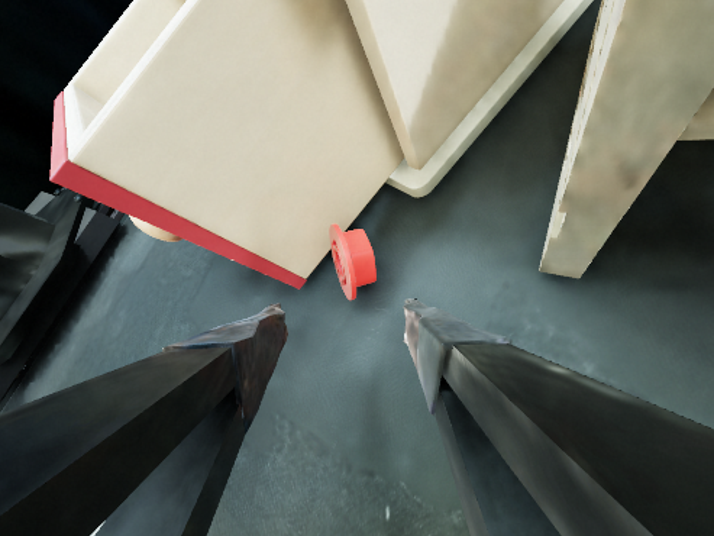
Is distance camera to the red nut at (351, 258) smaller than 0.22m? yep
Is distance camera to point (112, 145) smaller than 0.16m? yep
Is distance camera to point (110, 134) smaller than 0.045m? nope
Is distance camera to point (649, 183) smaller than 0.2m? yep
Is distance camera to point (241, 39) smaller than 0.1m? yep
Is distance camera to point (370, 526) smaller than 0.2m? yep
